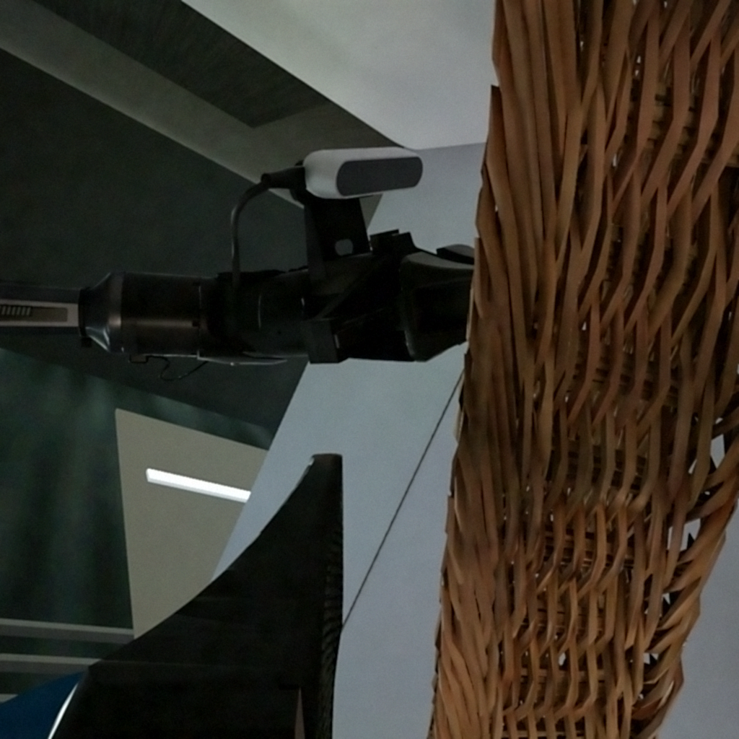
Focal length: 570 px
(1) How far from the camera would you say pixel <399, 595> is? Give it in inches. Tell me briefly.
Solution: The camera is separated from pixel <399, 595> by 24.6 inches.
(2) i need the depth for pixel <732, 47>
Give it in inches. Tell me briefly.
Solution: From the viewpoint of this photo, pixel <732, 47> is 3.8 inches away.
(3) What's the distance from my viewpoint to pixel <402, 198>? Give it in inches. Tell me briefly.
Solution: Looking through the camera, pixel <402, 198> is about 36.3 inches away.
(4) Find the distance between pixel <723, 236> and the camera. Give it in inches. Tell me briefly.
Solution: Looking through the camera, pixel <723, 236> is about 4.4 inches away.
(5) farther from camera: pixel <685, 572> than pixel <384, 14>? Answer yes or no.
Solution: no
(6) Pixel <703, 679> — depth? Give it in inches. Tell me briefly.
Solution: Looking through the camera, pixel <703, 679> is about 14.4 inches away.
